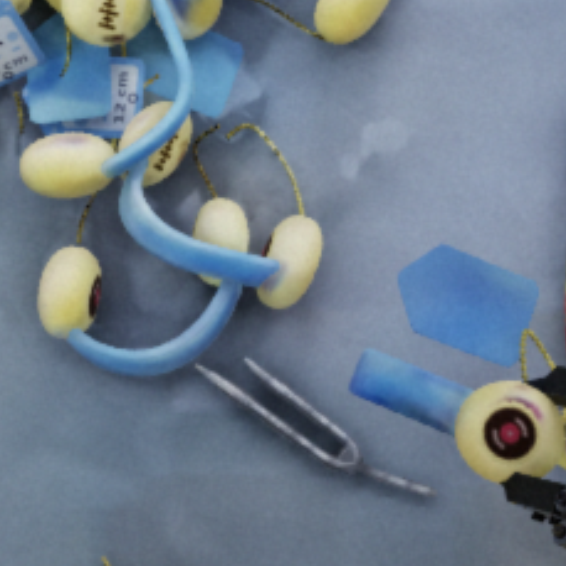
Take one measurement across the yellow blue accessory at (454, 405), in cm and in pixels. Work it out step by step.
Real span ≈ 9.1 cm
Edges: (360, 358), (560, 458)
Span in pixels = √((560 - 360)² + (458 - 358)²) = 224 px
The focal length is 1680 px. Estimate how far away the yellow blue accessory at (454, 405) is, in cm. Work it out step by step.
Distance from the camera = focal length · real span / span in pixels = 1680 · 9.1 / 224 = 68.2 cm
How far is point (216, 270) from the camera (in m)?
0.798
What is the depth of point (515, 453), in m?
0.677
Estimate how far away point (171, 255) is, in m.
0.793
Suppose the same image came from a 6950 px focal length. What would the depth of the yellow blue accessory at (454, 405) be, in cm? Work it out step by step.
Distance from the camera = focal length · real span / span in pixels = 6950 · 9.1 / 224 = 282.3 cm
